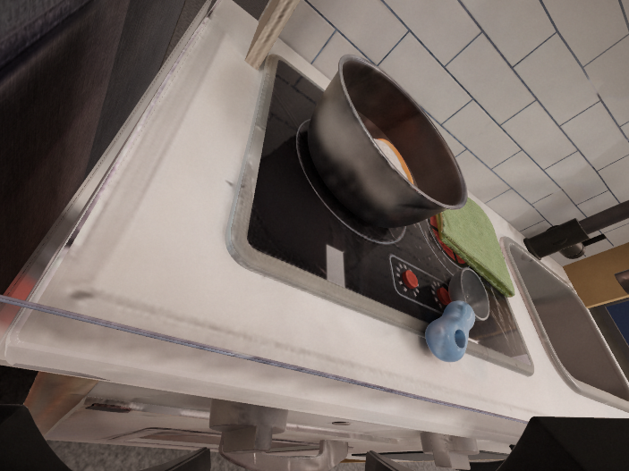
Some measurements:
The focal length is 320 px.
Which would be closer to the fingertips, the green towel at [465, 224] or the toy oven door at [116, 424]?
toy oven door
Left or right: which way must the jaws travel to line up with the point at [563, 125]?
right
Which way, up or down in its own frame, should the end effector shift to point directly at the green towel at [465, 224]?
up
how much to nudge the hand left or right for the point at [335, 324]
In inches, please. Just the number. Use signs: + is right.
0.9
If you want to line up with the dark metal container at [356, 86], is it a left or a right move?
right
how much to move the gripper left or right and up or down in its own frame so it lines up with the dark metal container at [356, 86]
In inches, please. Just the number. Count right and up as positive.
1.8, 6.8
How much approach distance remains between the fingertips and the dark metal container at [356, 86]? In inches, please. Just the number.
5.6
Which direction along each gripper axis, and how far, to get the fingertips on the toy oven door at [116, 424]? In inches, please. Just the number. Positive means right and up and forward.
-5.3, -2.8, 3.4
